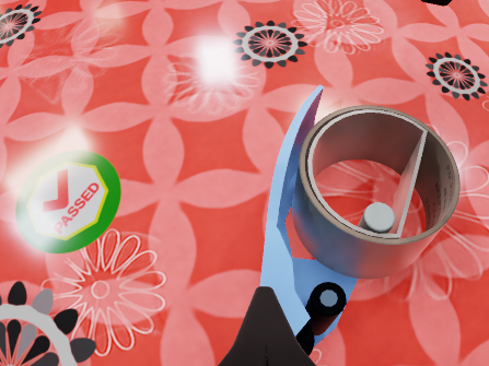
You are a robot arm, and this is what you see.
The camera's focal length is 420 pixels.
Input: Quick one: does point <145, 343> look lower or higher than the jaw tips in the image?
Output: Point <145, 343> is lower in the image.
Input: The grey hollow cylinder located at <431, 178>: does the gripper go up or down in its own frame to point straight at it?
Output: It's down.
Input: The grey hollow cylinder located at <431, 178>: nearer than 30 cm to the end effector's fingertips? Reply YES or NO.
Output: YES
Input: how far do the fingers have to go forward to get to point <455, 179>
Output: 7.5 cm in the pointing direction.
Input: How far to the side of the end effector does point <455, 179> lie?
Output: That's 9.7 cm right.
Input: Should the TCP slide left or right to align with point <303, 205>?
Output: For point <303, 205>, it's right.
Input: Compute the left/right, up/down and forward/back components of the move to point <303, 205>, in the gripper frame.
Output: Go 2.0 cm right, 1.8 cm down and 7.5 cm forward.
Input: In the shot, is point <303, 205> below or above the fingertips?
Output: In the shot, point <303, 205> is above the fingertips.
